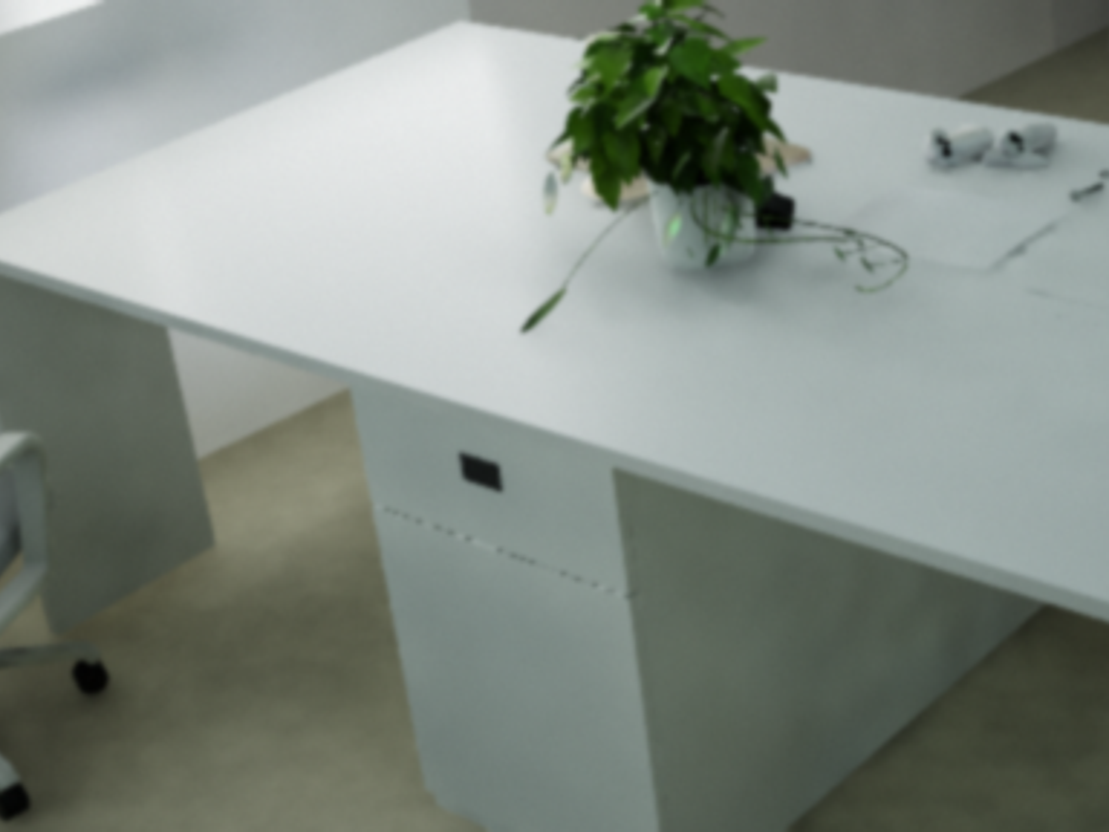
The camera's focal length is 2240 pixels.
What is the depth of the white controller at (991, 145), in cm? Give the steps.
Real size ~ 17.9 cm
Opposite edges: (927, 145), (1042, 145)
Size in the image = 1042 - 927 = 115 px
Depth = focal length * real size / size in the image = 2240 * 17.9 / 115 = 348.7 cm
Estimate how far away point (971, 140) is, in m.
3.393
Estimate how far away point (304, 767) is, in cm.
348.6
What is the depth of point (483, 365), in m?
2.951
